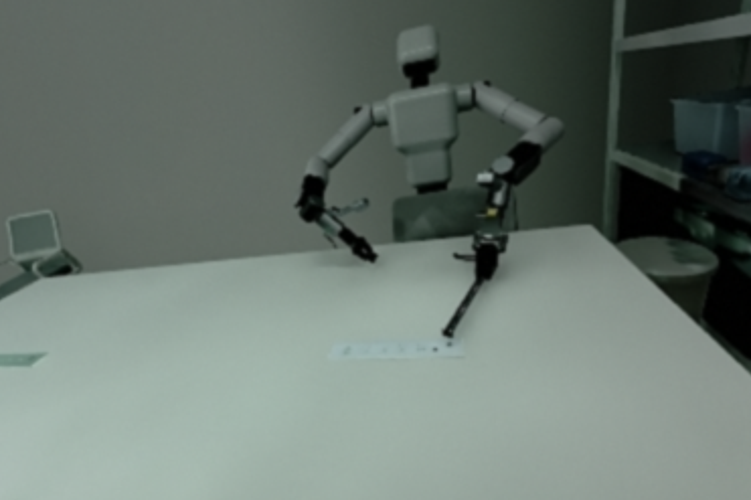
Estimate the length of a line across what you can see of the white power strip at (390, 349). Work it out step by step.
Actual span ≈ 29.3 cm
Opposite edges: (332, 351), (463, 347)
Apparent span = √((463 − 332)² + (351 − 347)²) = 131 px
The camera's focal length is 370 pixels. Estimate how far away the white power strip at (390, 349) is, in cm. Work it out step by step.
Depth = focal length × actual span ÷ apparent span = 370 × 29.3 ÷ 131 = 82.8 cm
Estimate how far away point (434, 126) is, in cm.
140.6
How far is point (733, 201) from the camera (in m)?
1.249
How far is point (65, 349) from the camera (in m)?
1.125
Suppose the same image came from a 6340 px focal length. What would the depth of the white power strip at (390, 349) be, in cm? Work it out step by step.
Depth = focal length × actual span ÷ apparent span = 6340 × 29.3 ÷ 131 = 1418.0 cm
